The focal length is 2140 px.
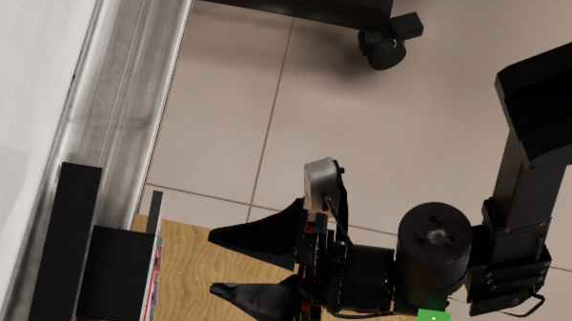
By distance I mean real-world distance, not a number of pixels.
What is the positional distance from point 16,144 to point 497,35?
1700 mm

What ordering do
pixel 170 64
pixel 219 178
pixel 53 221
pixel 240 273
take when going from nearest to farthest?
pixel 53 221 < pixel 170 64 < pixel 240 273 < pixel 219 178

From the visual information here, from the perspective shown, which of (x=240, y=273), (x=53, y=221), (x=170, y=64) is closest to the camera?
(x=53, y=221)

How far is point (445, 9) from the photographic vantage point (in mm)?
3059

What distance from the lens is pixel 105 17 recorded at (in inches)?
70.09

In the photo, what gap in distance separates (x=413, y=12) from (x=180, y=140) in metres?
0.373

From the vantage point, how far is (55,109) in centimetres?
161.8

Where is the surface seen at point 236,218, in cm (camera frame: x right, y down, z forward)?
(-6.5, 7.7, 283.1)

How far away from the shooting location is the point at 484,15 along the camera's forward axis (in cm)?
305.9

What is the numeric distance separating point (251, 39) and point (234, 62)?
0.048 metres

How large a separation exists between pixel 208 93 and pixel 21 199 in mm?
1417

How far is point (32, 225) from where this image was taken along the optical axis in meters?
1.654

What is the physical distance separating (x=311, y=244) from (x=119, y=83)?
206 millimetres

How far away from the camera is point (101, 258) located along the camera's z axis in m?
1.627

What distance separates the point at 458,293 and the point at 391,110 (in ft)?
0.984

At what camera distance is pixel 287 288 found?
1.884 metres

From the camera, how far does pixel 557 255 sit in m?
2.846

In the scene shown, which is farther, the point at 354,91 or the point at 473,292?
the point at 354,91

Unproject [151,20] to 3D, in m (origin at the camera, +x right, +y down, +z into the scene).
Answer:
(-0.112, -0.117, 1.780)

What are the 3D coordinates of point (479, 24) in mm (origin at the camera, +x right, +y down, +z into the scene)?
(275, -195, 3050)

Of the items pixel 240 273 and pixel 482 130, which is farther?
pixel 482 130

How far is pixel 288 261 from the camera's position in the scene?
176.7cm
